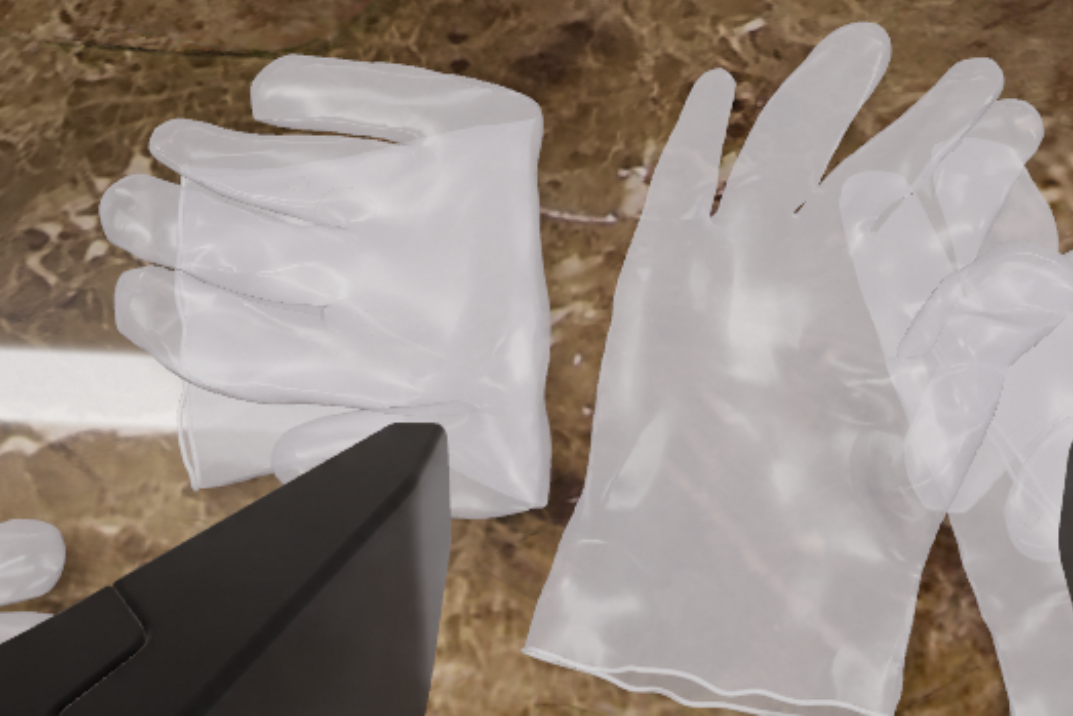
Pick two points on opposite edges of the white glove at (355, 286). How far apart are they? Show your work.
Physical span ≈ 12.3 cm
Edges: (115, 290), (545, 283)
Span in pixels = √((545 − 115)² + (290 − 283)²) = 430 px
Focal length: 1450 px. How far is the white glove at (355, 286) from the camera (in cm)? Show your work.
Distance from the camera = focal length × physical span / span in pixels = 1450 × 12.3 / 430 = 41.5 cm
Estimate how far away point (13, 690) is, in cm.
6.3
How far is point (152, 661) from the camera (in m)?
0.066
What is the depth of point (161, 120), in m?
0.462
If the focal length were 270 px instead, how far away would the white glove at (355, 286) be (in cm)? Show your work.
Distance from the camera = focal length × physical span / span in pixels = 270 × 12.3 / 430 = 7.7 cm
